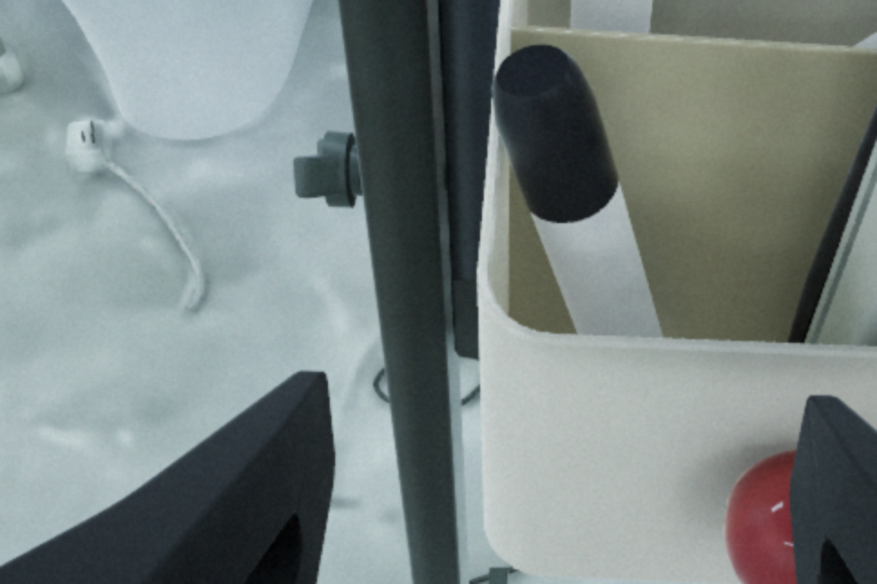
Tell me which way, left or right, the TCP should go for the surface at (x=394, y=211).
Answer:
left
Sideways adjustment for the marker located at (x=591, y=271)?
Answer:
0.3 cm to the right
What is the Euclidean distance from the gripper fingertips to the surface at (x=607, y=247)?
Answer:
8.1 cm
how far ahead along the gripper direction is the marker located at (x=591, y=271)
Answer:
7.7 cm
Say the depth of the surface at (x=394, y=211).
Answer:
28.1 cm
